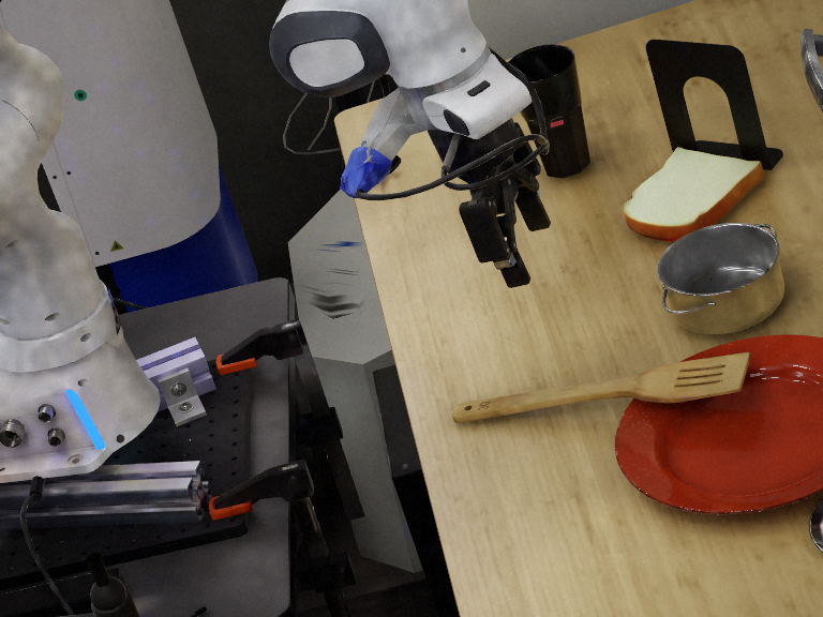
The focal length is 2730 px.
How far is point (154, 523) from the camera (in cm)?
270.6
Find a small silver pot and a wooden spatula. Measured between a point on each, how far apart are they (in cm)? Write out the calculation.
Small silver pot: pixel (706, 272), depth ≈ 272.6 cm
Wooden spatula: pixel (668, 389), depth ≈ 253.4 cm
Offset across the image ≈ 12.4 cm
Depth offset = 272.6 − 253.4 = 19.2 cm
Total distance = √(offset across the image² + depth offset²) = √(12.4² + 19.2²) = 22.9 cm
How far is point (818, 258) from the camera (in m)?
2.707
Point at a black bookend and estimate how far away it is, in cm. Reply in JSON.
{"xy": [702, 59], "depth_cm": 281.6}
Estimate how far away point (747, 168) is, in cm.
283.6
